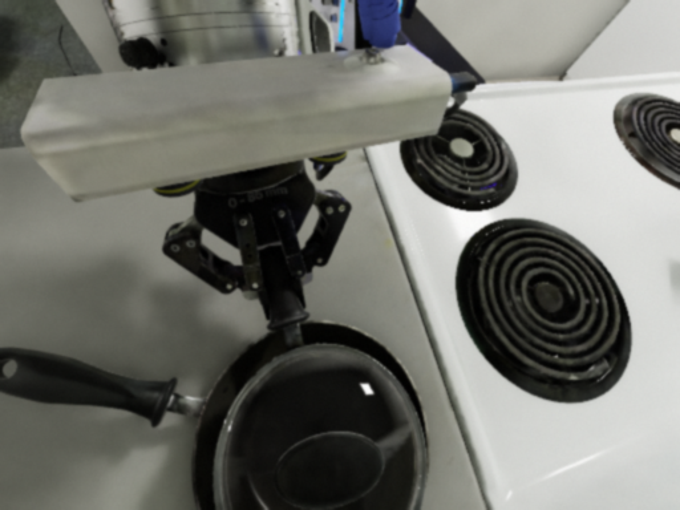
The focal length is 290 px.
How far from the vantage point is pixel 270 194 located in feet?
0.64

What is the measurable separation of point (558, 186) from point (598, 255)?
0.385ft

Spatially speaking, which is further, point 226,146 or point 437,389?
point 437,389

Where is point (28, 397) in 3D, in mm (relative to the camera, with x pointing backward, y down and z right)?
(-209, 104, -227)

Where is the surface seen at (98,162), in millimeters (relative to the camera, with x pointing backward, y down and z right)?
(-82, -26, -68)

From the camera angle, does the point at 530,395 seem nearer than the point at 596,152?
Yes

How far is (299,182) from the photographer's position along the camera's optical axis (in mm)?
198

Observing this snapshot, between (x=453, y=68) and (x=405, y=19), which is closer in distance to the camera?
(x=453, y=68)

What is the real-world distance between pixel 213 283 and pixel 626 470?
0.44 metres

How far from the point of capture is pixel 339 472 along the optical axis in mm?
162

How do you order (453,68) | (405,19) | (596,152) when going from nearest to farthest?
(596,152) → (453,68) → (405,19)

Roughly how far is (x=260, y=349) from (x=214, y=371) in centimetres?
5.6

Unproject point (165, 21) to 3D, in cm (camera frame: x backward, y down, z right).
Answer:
(-11.5, -9.3, -7.0)

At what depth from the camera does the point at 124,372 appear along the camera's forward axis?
28.0cm

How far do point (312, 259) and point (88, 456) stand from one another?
26.6 centimetres

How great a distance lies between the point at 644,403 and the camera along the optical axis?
0.34 m

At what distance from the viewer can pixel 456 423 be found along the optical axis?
30.1 cm

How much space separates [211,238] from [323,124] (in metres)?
0.28

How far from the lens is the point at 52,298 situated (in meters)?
0.30

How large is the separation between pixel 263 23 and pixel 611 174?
0.59 meters

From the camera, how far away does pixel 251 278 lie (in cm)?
22.1

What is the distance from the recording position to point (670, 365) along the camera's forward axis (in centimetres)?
36.0

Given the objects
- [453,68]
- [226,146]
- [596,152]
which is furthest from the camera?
[453,68]
